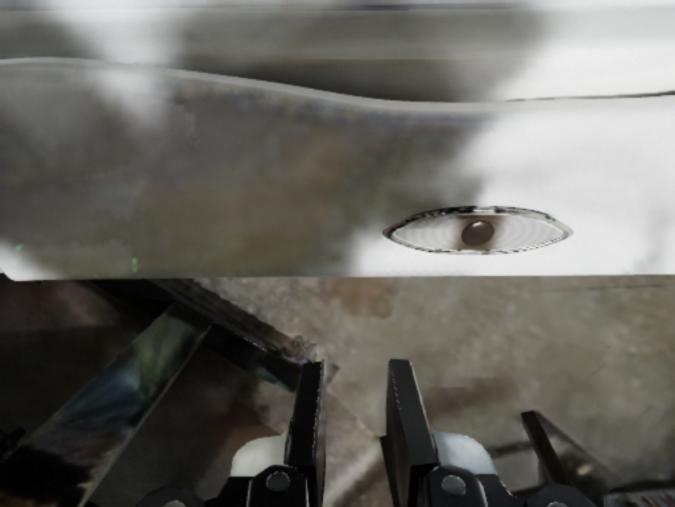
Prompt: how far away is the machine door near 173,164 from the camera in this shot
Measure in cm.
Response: approximately 21.2 centimeters

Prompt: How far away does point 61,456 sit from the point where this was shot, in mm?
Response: approximately 539 millimeters

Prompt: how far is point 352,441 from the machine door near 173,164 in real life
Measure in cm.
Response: approximately 119.2 centimeters

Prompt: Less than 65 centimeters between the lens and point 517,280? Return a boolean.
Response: false

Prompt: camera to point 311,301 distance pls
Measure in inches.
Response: approximately 45.4 inches

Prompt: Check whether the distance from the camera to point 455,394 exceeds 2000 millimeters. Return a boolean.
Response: false

